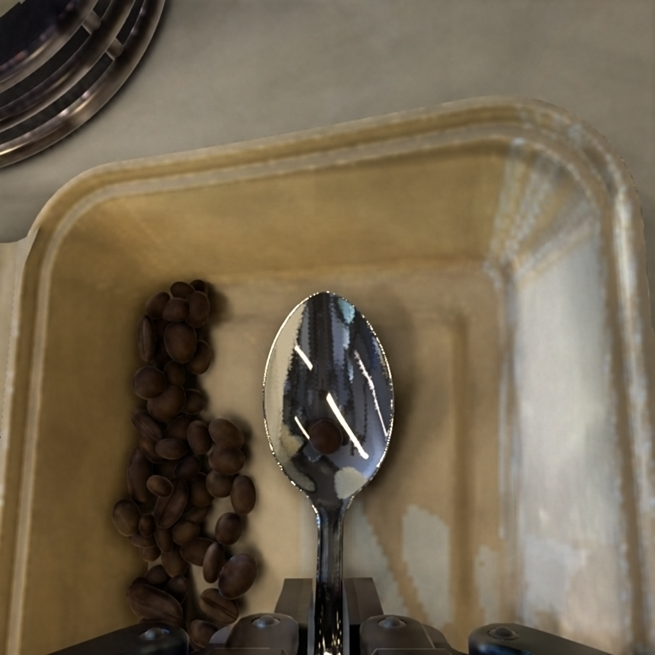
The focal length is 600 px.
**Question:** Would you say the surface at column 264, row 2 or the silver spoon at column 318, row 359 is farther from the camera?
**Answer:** the surface at column 264, row 2

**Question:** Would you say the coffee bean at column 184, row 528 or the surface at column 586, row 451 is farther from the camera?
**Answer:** the coffee bean at column 184, row 528

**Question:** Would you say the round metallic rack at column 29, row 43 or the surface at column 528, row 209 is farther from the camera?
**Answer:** the round metallic rack at column 29, row 43

